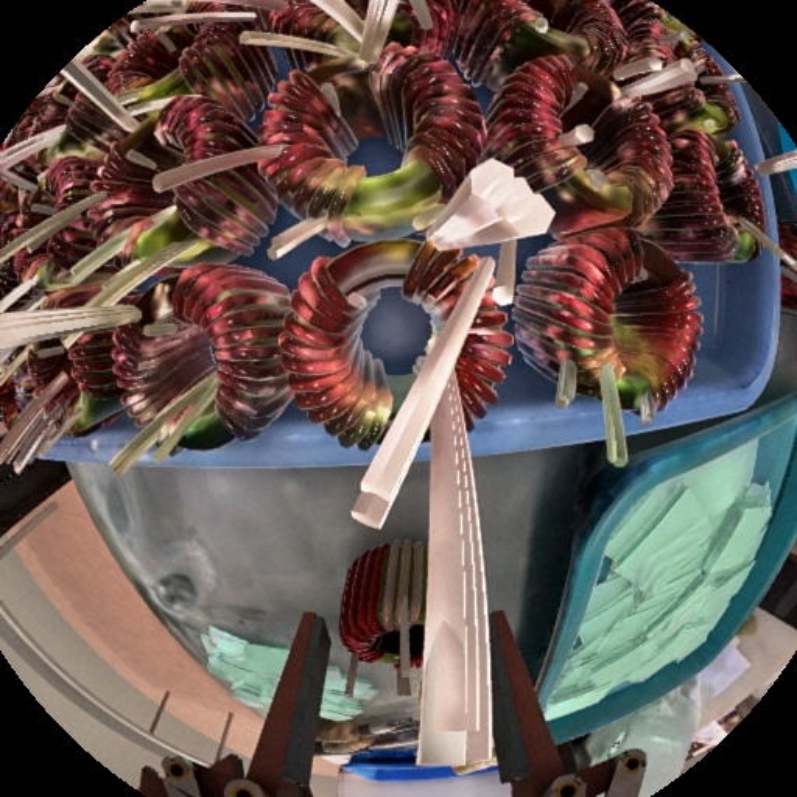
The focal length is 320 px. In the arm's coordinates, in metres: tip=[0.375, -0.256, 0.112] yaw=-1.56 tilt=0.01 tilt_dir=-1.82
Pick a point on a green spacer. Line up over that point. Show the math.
Green spacer: pixel (268, 657)
Going straight down, the gripper lands at: (402, 574)
Offset right in the picture: about -0.080 m
Offset up in the picture: about -0.083 m
Picture right, in the arm's axes = (cos(yaw), sin(yaw)) = (cos(-1.56), sin(-1.56)) = (0.011, -1.000)
Picture up, in the arm's axes = (-sin(yaw), cos(yaw)) = (1.000, 0.011)
Move = offset right * picture right + offset up * picture up = -0.080 * (0.011, -1.000) + (-0.083) * (1.000, 0.011) = (-0.084, 0.079) m
Goal = tip + move = (0.375, -0.256) + (-0.084, 0.079) = (0.291, -0.177) m
Distance to move = sqrt((-0.084)^2 + 0.079^2) = 0.115 m
Already lined up (within 0.02 m)? 0.115 >= 0.02, so no
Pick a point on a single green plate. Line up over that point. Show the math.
Single green plate: pixel (649, 553)
Going straight down, the gripper lands at: (402, 574)
Offset right in the picture: about 0.112 m
Offset up in the picture: about 0.009 m
Picture right, in the arm's axes = (cos(yaw), sin(yaw)) = (cos(-1.56), sin(-1.56)) = (0.011, -1.000)
Picture up, in the arm's axes = (-sin(yaw), cos(yaw)) = (1.000, 0.011)
Move = offset right * picture right + offset up * picture up = 0.112 * (0.011, -1.000) + 0.009 * (1.000, 0.011) = (0.010, -0.112) m
Goal = tip + move = (0.375, -0.256) + (0.010, -0.112) = (0.385, -0.368) m
Distance to move = sqrt(0.010^2 + (-0.112)^2) = 0.112 m
Already lined up (within 0.02 m)? 0.112 >= 0.02, so no
